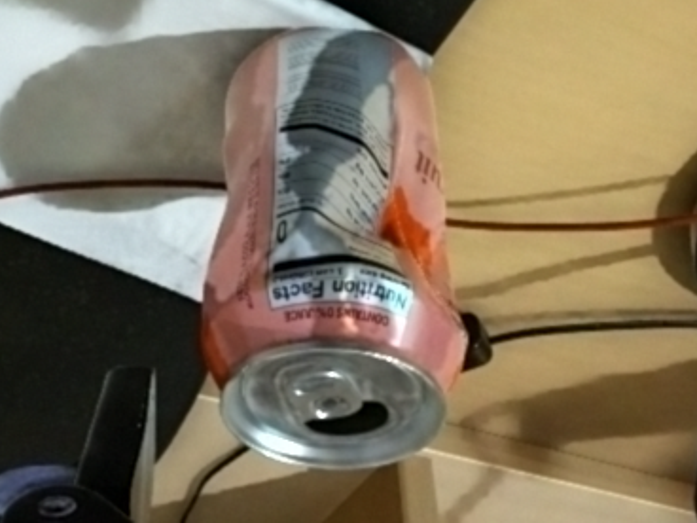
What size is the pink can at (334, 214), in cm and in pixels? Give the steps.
True size ~ 12.1 cm
Endpoints: (334, 28), (334, 469)
Size in pixels = 469 - 28 = 441 px
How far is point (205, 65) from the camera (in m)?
0.311
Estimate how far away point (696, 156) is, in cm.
34.3
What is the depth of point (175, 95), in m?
0.321
